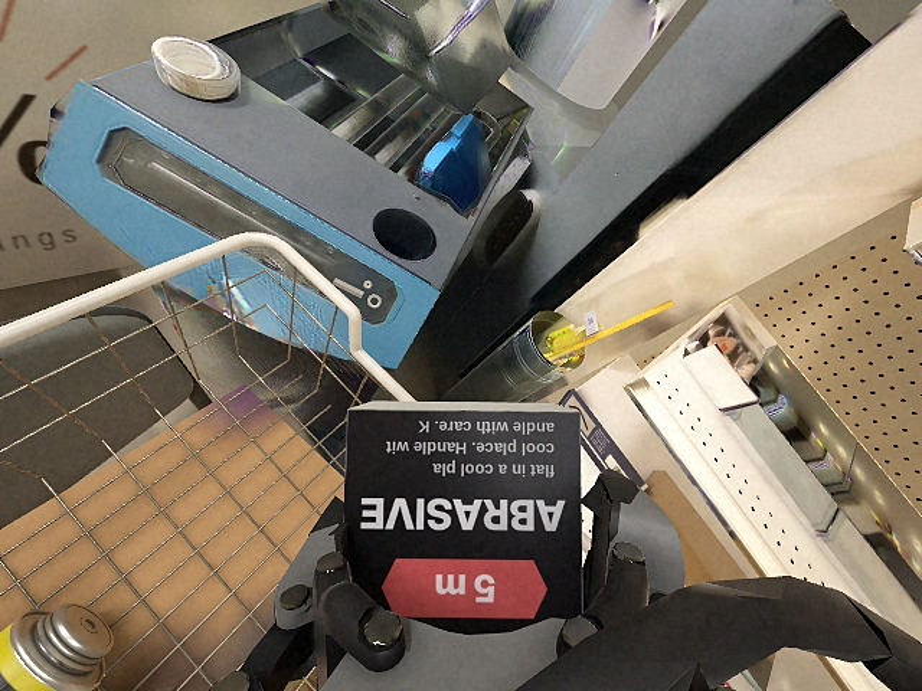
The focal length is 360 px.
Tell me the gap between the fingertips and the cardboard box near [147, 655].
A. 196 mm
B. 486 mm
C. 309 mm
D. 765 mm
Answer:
C.
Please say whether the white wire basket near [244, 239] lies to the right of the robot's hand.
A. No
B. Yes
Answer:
A.
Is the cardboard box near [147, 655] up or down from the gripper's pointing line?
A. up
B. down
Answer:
B.
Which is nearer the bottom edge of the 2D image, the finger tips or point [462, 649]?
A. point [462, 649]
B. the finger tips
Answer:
A.
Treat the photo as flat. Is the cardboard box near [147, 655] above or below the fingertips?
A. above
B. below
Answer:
B.
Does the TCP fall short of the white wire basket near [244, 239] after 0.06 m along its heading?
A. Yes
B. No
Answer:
A.
